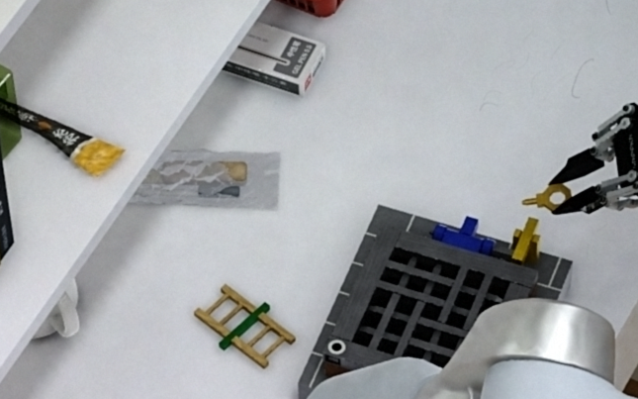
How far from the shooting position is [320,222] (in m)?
3.001

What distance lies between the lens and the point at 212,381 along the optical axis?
9.497ft

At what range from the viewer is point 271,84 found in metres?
3.095

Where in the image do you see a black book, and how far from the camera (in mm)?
(0, 214), 2514 mm

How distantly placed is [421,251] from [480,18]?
35.6 cm

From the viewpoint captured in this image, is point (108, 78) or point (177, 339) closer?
point (108, 78)

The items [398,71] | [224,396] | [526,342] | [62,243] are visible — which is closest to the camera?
[526,342]

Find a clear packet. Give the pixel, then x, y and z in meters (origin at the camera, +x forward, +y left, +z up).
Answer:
(198, 186), at (3.011, 0.115, 0.012)

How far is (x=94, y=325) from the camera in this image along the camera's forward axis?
9.626 feet

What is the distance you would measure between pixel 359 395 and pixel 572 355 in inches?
9.03

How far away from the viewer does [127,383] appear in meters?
2.895

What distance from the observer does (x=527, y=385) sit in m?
2.083

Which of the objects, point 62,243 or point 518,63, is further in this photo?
point 518,63

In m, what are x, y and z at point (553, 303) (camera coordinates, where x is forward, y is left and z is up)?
(2.106, -0.157, -0.069)

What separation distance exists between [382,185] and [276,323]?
0.631 feet

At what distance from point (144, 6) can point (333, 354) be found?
36.2cm

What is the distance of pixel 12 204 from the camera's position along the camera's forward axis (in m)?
2.588

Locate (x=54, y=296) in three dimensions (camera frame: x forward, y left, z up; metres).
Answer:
(2.541, 0.213, -0.078)

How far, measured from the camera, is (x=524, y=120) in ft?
10.075
